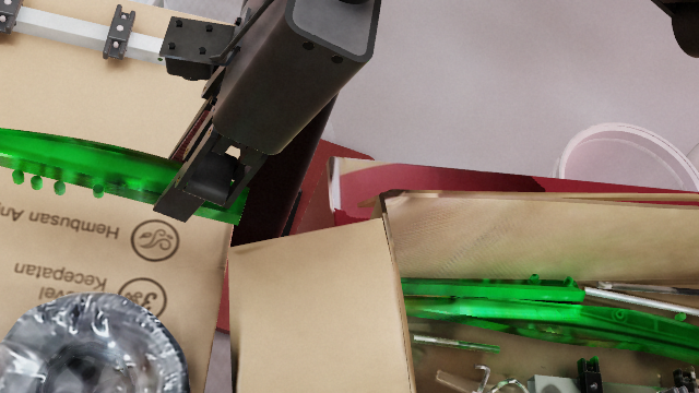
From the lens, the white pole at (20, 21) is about 72.6cm away.
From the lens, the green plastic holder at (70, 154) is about 57.5cm away.
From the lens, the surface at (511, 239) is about 71.5cm away.
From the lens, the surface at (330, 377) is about 57.7cm away.
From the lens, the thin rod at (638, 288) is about 81.3cm away.
